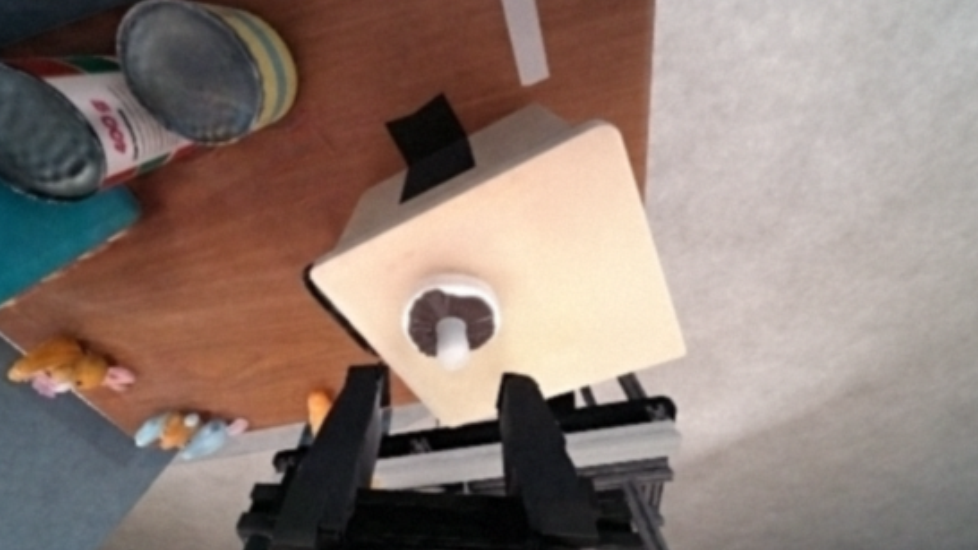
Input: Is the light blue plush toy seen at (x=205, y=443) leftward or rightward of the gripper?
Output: left
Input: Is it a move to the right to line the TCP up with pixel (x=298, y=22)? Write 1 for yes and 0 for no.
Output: 0
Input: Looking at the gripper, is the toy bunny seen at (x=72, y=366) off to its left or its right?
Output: left
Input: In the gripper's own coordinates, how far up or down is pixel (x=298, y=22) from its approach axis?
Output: up 120 mm
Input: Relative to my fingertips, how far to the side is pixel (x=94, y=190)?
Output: left 167 mm
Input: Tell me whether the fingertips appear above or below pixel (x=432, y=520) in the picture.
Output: above
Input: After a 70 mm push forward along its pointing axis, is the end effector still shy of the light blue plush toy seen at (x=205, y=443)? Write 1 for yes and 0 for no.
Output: 1
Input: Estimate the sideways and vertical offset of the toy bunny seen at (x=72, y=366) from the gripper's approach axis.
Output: left 342 mm; down 150 mm
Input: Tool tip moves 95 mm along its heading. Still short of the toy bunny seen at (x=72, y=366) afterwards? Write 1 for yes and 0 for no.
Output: 1
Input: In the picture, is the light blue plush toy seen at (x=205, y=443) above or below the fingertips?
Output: below
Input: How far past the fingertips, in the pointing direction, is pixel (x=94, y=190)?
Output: 68 mm
